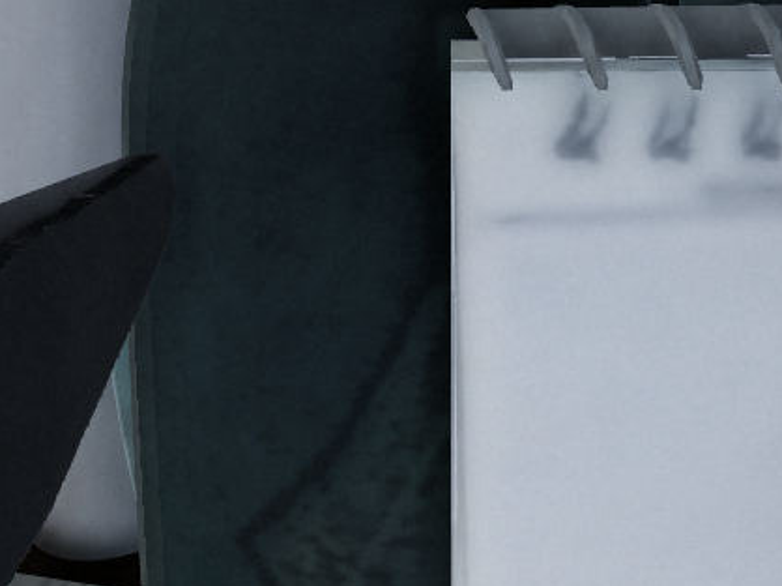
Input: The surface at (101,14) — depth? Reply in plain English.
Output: Approximately 7.5 inches.
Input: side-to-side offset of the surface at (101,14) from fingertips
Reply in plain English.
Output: Maybe 3.1 inches to the left.
